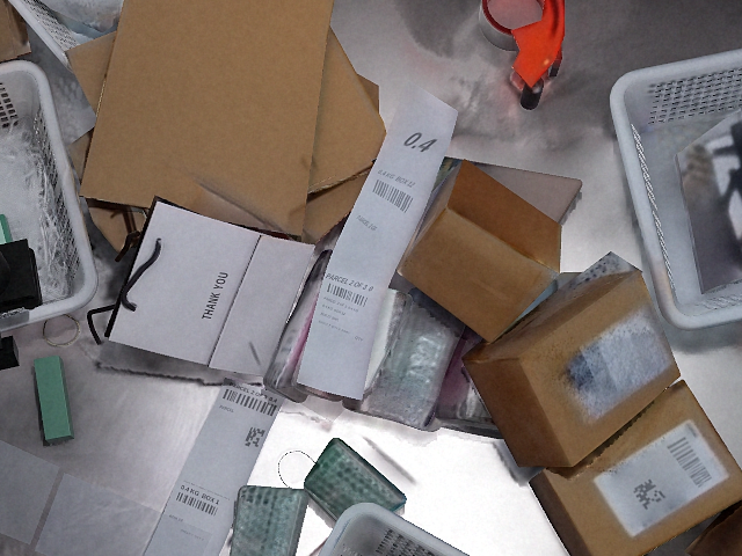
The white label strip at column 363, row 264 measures 0.07 metres across.
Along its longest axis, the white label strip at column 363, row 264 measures 0.37 metres.
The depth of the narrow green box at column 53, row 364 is 2.05 metres.
